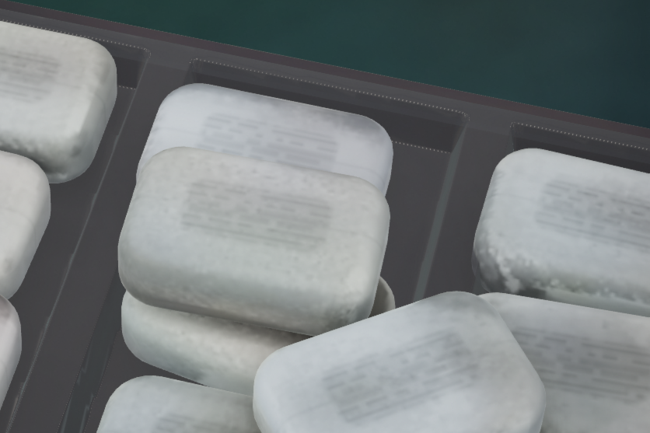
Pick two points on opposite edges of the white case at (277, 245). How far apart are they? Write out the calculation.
Physical span: about 9.1 cm
Endpoints: (125, 217), (382, 265)
Apparent span = sqrt((382 - 125)^2 + (265 - 217)^2) = 261 px
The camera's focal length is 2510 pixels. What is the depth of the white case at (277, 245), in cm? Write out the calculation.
Depth = focal length * physical span / apparent span = 2510 * 9.1 / 261 = 87.5 cm
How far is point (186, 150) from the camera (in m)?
0.891
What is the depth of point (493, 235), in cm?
90.7
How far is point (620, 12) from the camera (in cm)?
204.9
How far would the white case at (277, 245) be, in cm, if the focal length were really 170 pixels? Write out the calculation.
Depth = focal length * physical span / apparent span = 170 * 9.1 / 261 = 5.9 cm
